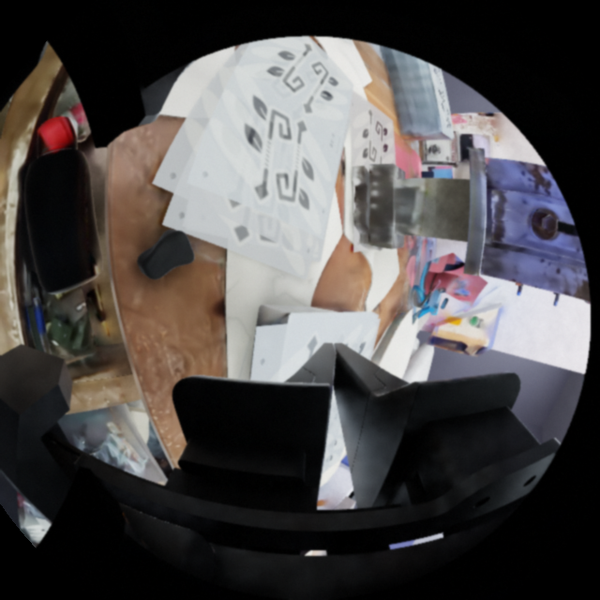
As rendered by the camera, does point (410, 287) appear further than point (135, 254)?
Yes

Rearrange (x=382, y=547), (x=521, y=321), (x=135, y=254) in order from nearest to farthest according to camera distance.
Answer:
(x=382, y=547) → (x=135, y=254) → (x=521, y=321)

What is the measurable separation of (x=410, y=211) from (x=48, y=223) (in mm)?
328

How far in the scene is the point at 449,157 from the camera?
52.7 cm

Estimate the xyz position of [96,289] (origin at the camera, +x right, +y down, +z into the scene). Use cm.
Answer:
(-23.0, -1.2, 21.6)

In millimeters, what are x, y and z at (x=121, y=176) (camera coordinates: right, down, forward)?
(-99, -68, 101)

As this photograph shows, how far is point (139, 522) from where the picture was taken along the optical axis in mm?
12

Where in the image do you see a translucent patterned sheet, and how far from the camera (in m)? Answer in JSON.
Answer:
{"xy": [247, 217], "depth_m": 0.164}

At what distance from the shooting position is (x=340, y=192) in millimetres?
250

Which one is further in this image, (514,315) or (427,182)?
(514,315)

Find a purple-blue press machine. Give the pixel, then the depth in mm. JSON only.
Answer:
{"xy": [537, 233], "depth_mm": 150}

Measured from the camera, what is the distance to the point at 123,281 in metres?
0.117

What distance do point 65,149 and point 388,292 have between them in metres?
0.455

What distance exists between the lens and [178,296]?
146 millimetres

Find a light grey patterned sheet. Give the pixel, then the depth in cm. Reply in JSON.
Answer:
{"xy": [289, 178], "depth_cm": 18.2}

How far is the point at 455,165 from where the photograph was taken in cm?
52.8

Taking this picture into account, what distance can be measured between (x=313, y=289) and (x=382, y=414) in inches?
7.68

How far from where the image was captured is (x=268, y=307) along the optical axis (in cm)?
19.2

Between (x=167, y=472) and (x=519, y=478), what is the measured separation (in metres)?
1.730

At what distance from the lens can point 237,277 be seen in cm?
17.4
